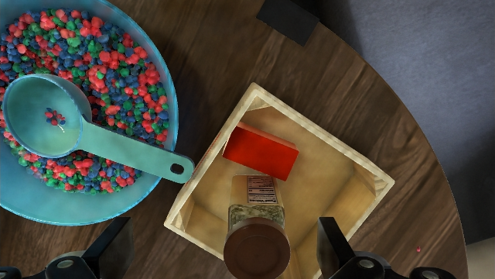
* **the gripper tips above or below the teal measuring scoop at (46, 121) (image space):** Below.
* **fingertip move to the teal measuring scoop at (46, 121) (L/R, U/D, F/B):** Left: 0.150 m, up: 0.033 m, forward: 0.113 m.
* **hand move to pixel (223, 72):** Left: 0.010 m, up: 0.071 m, forward: 0.152 m.
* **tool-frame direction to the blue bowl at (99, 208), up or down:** Down.
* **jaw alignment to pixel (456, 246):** Right: 0.221 m, down: 0.100 m.
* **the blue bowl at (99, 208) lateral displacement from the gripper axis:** Left: 0.107 m.
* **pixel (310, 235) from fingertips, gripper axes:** Right: 0.071 m, down: 0.083 m, forward: 0.144 m.
